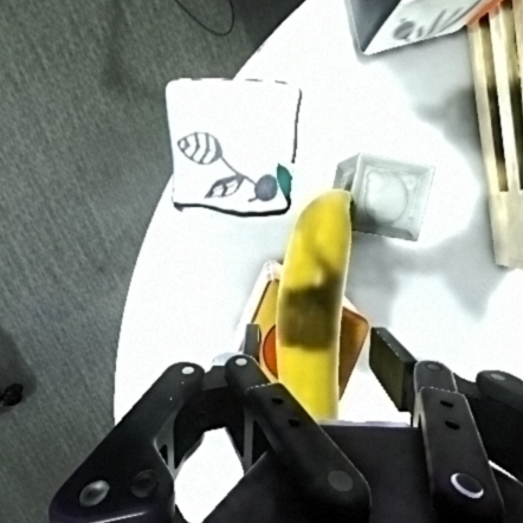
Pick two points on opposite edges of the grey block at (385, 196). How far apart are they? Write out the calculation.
Actual span ≈ 7.6 cm
Endpoints: (332, 186), (426, 204)
Span in pixels = √((426 − 332)² + (204 − 186)²) = 96 px
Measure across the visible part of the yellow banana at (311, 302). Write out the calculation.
Actual span ≈ 3.6 cm
Endpoints: (277, 300), (343, 305)
Span in pixels = √((343 − 277)² + (305 − 300)²) = 66 px
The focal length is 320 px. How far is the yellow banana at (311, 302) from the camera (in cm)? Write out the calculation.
Depth = focal length × actual span / span in pixels = 320 × 3.6 / 66 = 17.5 cm
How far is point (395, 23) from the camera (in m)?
0.211
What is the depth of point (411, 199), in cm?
22.5
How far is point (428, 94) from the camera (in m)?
0.266
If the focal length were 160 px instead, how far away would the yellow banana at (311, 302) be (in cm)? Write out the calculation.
Depth = focal length × actual span / span in pixels = 160 × 3.6 / 66 = 8.7 cm
